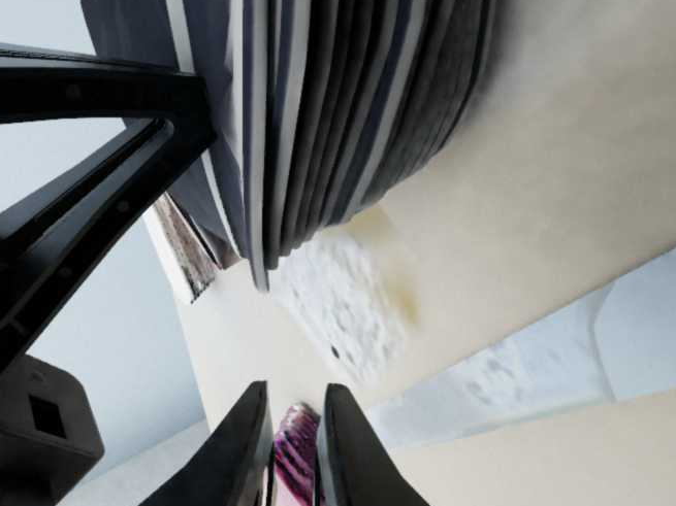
How far from the camera would you say point (34, 477) is in cm? Use a full sentence.
Answer:
Measured from the camera, point (34, 477) is 13.0cm away.
Please report the distance between the lens and point (554, 78). (Unit: cm) Use a full sentence.
Answer:
The range from the camera to point (554, 78) is 10.6cm.
Find the distance between point (141, 292) and the camera. (Unit: cm) Use a full sentence.
Answer:
Point (141, 292) has a depth from the camera of 188.2cm.
What's the as-the-crow-flies distance from point (541, 419) to point (554, 78) in cm? Use a full sentence.
Answer:
Point (541, 419) and point (554, 78) are 9.5cm apart.
Guess how far point (591, 269) is from the lens. (Unit: cm) Use a full sentence.
Answer:
In this image, the depth of point (591, 269) is roughly 11.5cm.
Estimate the depth separation of point (541, 419) relative to point (358, 153). (Unit: cm) Use a full sentence.
Answer:
Point (541, 419) is farther from the camera than point (358, 153) by 6.3cm.
